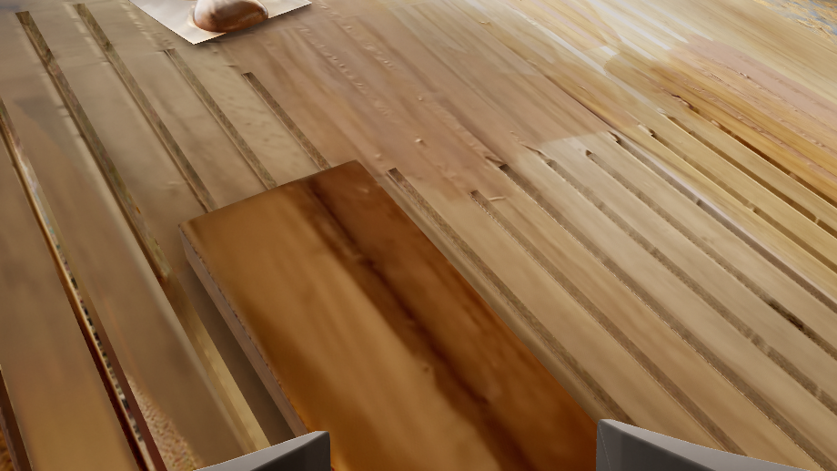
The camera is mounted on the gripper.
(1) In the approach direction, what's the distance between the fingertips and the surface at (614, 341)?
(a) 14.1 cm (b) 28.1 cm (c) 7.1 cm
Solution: (a)
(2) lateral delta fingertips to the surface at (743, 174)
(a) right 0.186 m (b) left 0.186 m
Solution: (a)
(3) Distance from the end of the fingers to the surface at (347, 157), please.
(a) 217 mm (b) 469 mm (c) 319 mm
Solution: (a)
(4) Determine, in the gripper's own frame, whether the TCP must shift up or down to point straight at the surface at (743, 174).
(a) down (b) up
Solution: (b)
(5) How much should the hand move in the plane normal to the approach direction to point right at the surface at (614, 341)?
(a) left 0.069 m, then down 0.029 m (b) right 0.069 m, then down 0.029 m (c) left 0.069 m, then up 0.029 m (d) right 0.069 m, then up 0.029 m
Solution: (b)
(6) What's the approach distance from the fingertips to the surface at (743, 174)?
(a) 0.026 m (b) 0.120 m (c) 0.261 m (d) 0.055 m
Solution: (c)
